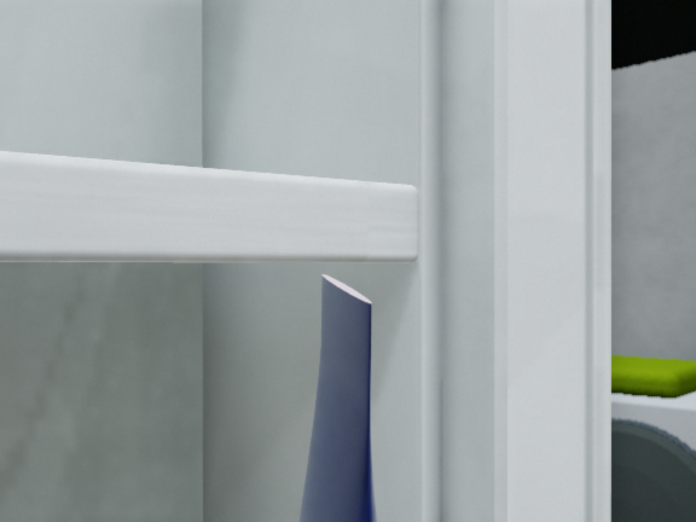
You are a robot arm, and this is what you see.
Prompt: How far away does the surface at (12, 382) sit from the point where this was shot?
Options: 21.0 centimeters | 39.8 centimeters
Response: 21.0 centimeters

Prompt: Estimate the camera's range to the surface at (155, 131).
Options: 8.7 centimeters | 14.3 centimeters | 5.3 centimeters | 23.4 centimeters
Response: 23.4 centimeters

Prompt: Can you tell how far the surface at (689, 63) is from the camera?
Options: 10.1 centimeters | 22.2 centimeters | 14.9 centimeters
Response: 22.2 centimeters

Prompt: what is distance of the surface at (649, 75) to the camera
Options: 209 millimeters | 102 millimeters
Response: 209 millimeters

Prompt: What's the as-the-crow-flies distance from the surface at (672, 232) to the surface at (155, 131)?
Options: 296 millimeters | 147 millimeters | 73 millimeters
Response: 147 millimeters

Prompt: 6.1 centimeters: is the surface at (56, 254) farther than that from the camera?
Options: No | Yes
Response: Yes

